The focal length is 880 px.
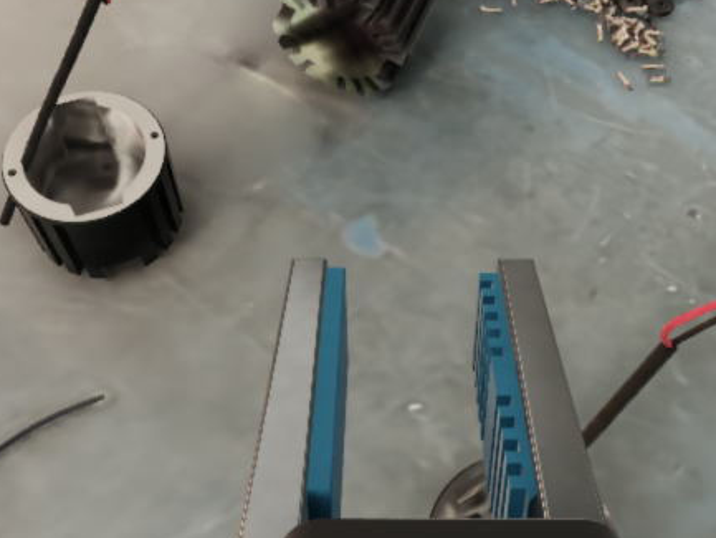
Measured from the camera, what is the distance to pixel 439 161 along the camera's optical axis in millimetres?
326

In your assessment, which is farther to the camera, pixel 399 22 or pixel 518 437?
pixel 399 22

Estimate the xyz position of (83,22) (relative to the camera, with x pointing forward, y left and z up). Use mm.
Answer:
(229, 71, 64)

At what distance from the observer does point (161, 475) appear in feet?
0.89

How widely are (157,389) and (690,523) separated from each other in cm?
17.0

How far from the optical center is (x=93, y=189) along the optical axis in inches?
11.76

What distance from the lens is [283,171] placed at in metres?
0.32

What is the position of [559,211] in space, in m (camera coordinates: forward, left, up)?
(0.317, -0.073, 0.021)

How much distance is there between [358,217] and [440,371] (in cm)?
6.4

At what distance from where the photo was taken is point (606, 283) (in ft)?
1.00

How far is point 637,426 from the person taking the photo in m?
0.28

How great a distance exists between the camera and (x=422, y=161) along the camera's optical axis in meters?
0.33

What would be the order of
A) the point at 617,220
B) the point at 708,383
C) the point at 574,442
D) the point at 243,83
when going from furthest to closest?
the point at 243,83 → the point at 617,220 → the point at 708,383 → the point at 574,442

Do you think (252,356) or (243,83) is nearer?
(252,356)

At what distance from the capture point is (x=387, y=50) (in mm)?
312

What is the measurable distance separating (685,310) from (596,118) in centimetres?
8.4

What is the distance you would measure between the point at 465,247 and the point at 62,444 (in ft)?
0.48
